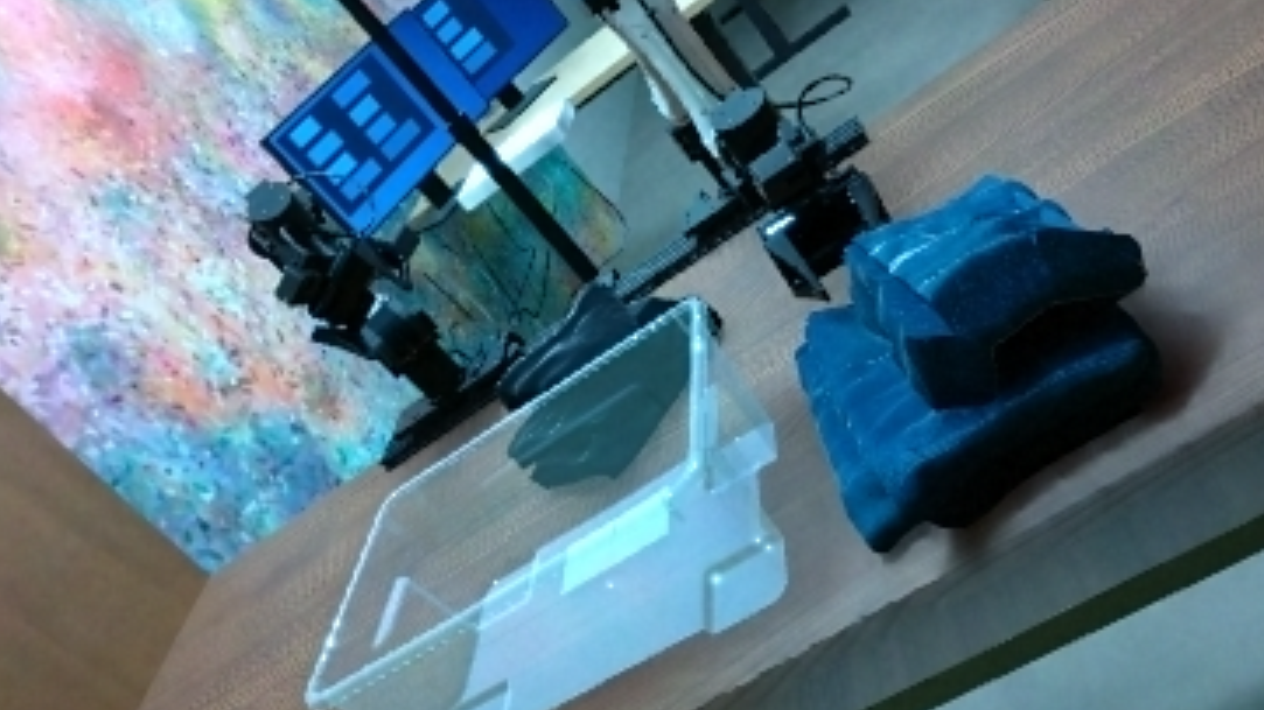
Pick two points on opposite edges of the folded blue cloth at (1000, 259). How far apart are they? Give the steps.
Physical span ~ 15.8 cm
Edges: (889, 345), (1064, 210)
Apparent span = sqrt((1064 - 889)**2 + (345 - 210)**2) = 221 px
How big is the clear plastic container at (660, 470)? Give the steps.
Physical span ~ 41.1 cm
Edges: (340, 706), (771, 423)
Apparent span = sqrt((771 - 340)**2 + (706 - 423)**2) = 516 px
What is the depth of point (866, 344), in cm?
92.0
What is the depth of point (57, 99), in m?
2.134
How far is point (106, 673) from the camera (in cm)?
154.9
